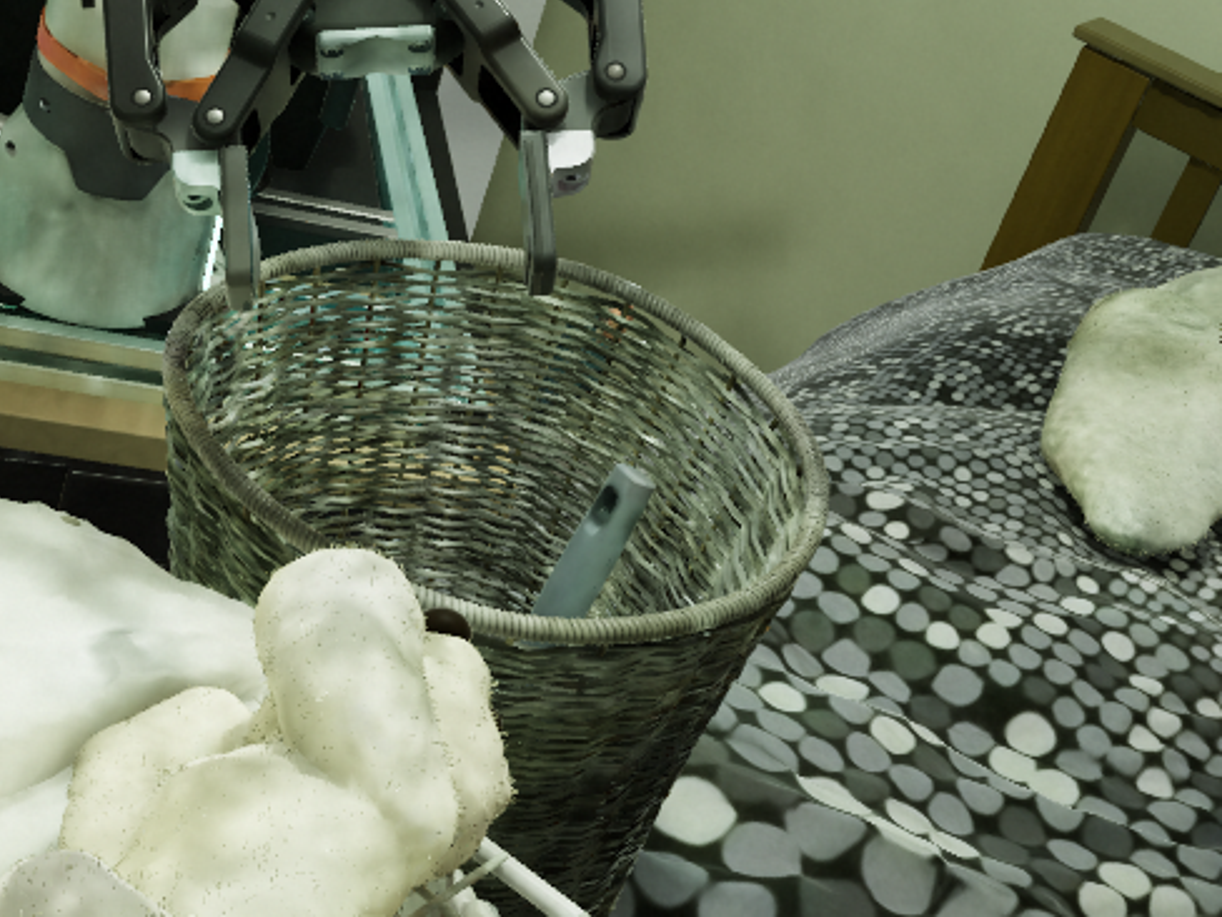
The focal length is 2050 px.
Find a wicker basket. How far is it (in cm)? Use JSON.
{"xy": [567, 818], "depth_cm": 82.9}
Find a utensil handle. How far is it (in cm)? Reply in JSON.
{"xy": [577, 564], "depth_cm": 90.1}
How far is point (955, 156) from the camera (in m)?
2.303
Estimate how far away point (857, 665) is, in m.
1.278
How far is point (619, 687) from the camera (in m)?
0.769
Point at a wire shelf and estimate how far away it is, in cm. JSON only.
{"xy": [522, 883], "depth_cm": 53.5}
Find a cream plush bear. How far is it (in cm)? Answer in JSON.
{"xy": [294, 808], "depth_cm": 43.7}
